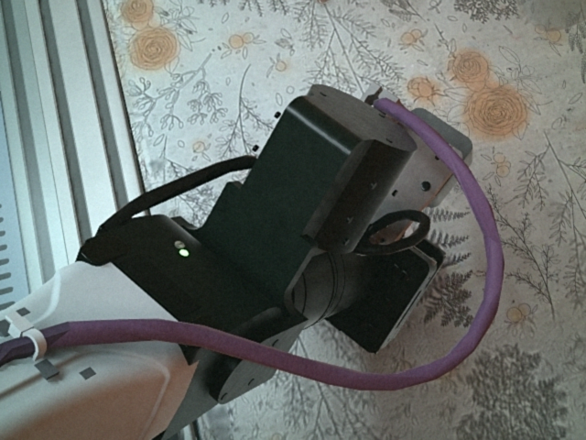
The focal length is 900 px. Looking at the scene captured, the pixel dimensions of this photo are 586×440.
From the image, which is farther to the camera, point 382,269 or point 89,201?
point 89,201

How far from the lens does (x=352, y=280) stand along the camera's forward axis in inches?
18.75

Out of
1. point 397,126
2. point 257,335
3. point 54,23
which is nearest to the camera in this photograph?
point 257,335

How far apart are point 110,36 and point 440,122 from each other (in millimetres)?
332

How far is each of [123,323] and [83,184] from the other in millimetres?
366

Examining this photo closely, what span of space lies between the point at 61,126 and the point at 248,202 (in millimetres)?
331

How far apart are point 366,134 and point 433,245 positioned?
0.149 meters

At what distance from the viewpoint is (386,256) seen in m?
0.506

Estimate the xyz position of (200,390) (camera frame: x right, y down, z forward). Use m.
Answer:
(-0.037, 0.068, 0.360)

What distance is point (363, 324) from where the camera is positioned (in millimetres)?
514

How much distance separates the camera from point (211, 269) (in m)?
0.370

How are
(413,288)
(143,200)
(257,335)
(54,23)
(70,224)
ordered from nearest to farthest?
(257,335)
(143,200)
(413,288)
(70,224)
(54,23)

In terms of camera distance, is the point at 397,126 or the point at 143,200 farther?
the point at 397,126

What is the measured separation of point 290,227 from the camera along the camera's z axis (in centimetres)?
39.1

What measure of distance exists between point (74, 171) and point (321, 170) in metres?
0.333

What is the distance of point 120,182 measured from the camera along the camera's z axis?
2.161 feet

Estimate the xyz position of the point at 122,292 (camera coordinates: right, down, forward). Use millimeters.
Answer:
(-64, 27, 337)

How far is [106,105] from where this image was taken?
0.685 metres

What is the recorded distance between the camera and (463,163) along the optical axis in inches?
16.63

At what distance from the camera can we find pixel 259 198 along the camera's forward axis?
397 mm

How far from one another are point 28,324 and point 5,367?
0.016m

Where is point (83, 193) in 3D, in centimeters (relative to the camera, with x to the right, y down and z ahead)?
(-15.1, -1.9, 65.3)

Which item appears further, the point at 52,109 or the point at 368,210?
the point at 52,109
